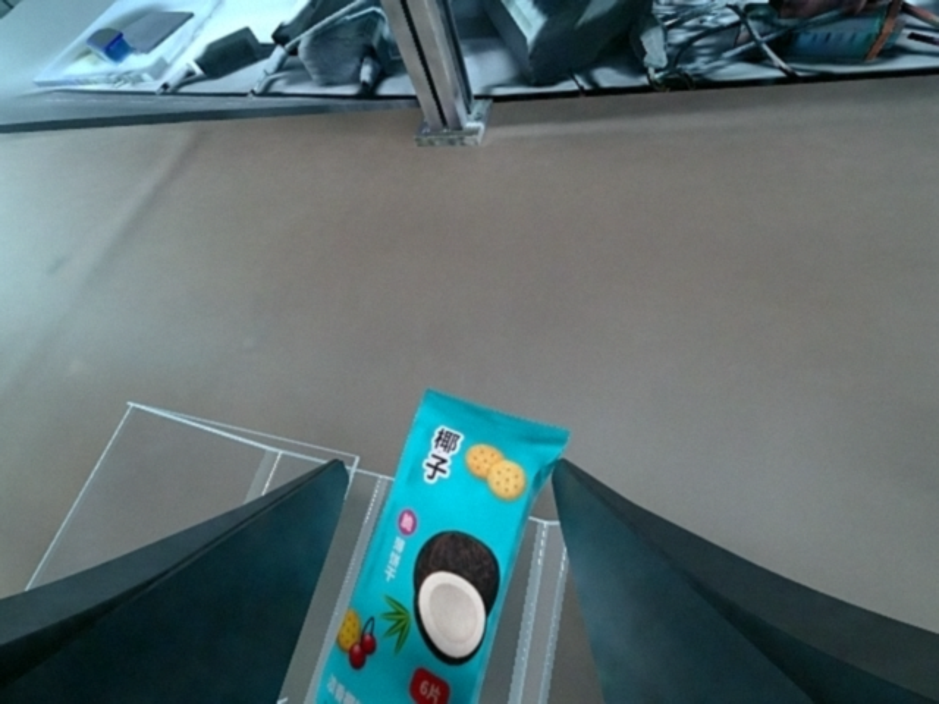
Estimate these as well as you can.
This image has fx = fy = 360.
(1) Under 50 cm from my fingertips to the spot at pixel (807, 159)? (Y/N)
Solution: Y
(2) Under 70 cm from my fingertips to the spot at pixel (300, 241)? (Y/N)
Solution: Y
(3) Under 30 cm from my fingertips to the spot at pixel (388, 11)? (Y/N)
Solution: N
